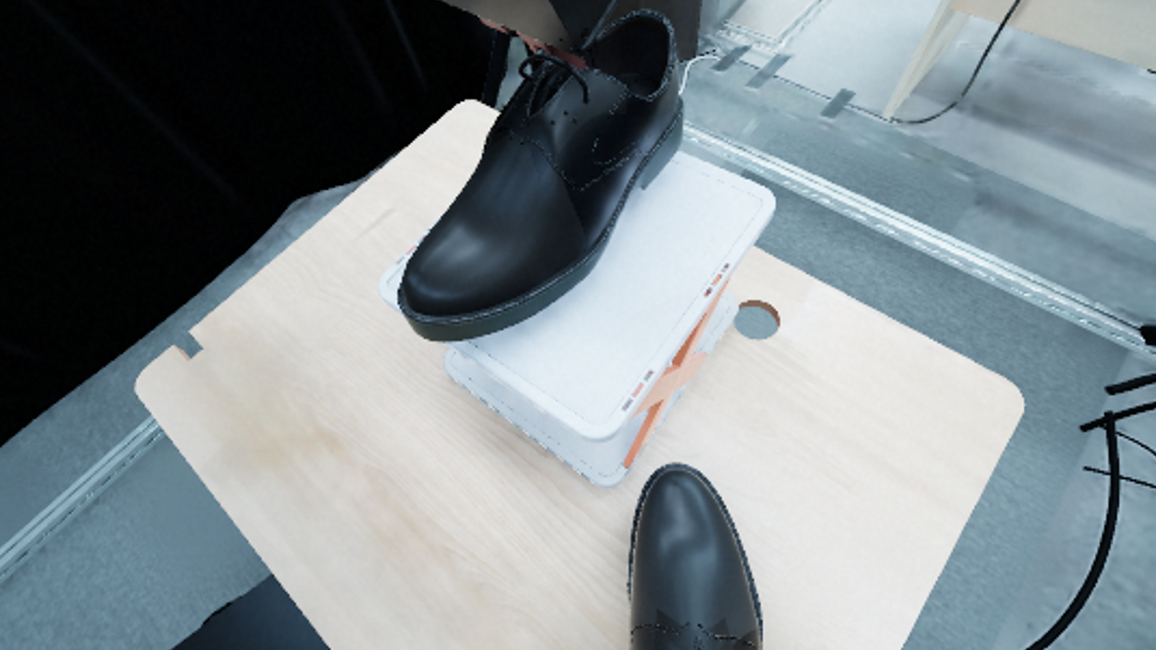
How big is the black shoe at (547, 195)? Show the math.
Real size ≈ 27.2 cm
Endpoints: (464, 340), (654, 11)
Apparent size = √((654 - 464)² + (340 - 11)²) = 380 px
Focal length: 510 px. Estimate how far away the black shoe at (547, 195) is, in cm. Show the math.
Depth = focal length × real size / apparent size = 510 × 27.2 / 380 = 36.5 cm
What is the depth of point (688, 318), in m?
0.378
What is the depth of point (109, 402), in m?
1.485
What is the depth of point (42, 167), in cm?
113.5
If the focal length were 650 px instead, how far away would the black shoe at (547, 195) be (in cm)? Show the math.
Depth = focal length × real size / apparent size = 650 × 27.2 / 380 = 46.5 cm
